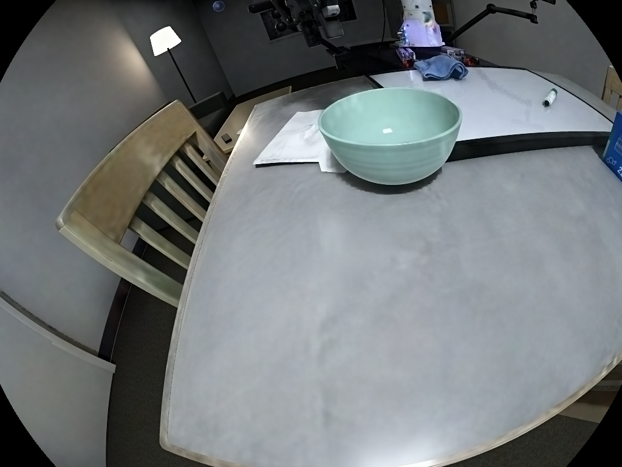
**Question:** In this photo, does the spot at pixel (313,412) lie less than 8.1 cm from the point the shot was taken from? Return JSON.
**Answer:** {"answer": false}

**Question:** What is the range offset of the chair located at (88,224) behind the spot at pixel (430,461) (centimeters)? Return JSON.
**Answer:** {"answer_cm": 13.1}

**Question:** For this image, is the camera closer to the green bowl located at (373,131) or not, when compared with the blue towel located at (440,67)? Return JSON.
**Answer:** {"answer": true}

